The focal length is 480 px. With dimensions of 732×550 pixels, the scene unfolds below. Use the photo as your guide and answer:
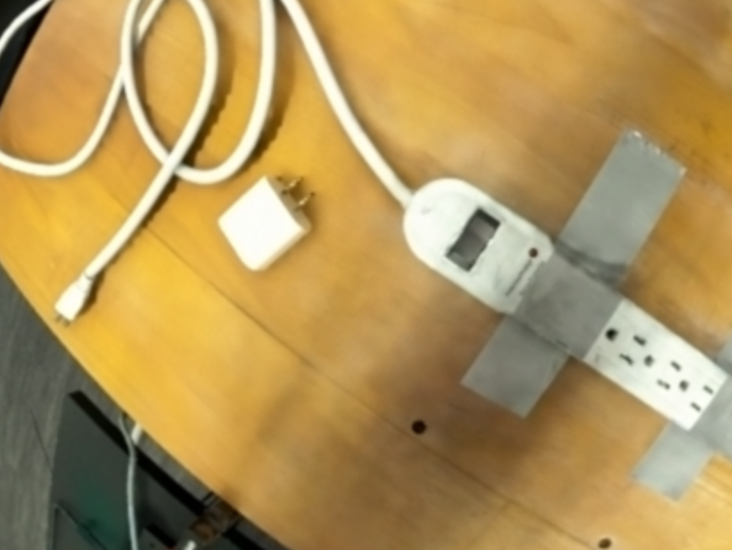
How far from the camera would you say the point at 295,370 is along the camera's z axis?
0.31 meters

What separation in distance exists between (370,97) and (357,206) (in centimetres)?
7.0

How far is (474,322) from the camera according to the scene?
0.28 m

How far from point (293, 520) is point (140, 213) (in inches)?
9.76

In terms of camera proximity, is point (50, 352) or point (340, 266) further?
point (50, 352)

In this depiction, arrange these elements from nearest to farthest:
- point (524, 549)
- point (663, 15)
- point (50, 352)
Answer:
point (663, 15) < point (524, 549) < point (50, 352)

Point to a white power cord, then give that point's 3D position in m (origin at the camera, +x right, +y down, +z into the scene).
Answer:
(241, 154), at (-0.079, -0.075, 0.289)

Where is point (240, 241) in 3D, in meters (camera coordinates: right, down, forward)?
(-0.077, -0.020, 0.286)

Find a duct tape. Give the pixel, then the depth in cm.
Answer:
(570,302), 23.9 cm

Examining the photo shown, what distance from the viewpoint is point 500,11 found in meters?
0.26

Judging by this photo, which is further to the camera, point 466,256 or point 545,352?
point 545,352

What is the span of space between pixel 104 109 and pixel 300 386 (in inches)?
10.59

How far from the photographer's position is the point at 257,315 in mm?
316

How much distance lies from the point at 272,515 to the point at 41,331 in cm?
148.3

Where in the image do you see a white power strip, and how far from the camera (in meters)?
(445, 202), 0.253 meters

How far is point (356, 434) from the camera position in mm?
304

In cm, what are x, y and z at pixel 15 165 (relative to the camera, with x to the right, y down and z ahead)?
(-33.3, -10.0, 36.0)

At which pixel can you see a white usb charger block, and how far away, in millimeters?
(265, 216), 281 millimeters

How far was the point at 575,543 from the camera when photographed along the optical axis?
0.885 feet

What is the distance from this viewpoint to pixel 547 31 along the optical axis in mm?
257

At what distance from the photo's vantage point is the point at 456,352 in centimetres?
28.4
